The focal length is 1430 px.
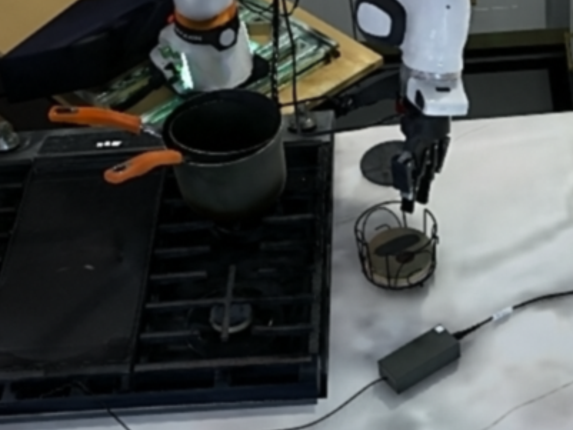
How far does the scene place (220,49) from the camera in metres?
2.73

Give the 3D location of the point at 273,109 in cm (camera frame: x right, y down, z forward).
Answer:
(-2.0, -16.6, 224.4)

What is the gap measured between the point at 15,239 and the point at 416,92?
70.3cm

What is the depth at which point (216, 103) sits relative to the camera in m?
2.29

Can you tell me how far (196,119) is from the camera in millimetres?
2283

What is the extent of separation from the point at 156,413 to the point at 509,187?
0.67 meters

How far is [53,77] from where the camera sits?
111.50 inches

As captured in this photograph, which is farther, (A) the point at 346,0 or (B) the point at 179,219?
(A) the point at 346,0

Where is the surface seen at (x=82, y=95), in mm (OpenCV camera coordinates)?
(-409, -241, 2900)

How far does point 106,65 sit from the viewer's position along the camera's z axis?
2848 millimetres

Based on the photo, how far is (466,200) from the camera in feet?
7.37

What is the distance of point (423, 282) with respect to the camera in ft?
6.93

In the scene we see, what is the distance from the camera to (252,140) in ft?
7.58

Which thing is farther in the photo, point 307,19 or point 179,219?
point 307,19

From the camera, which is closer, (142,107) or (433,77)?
(433,77)

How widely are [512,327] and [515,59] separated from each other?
2083 mm

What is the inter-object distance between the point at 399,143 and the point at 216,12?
1.702 feet

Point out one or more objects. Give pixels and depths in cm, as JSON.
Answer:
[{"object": "griddle plate", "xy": [72, 289], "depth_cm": 218.0}, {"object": "dark pot", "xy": [215, 120], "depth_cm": 230.0}, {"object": "black power adapter", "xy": [417, 356], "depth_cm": 197.8}]
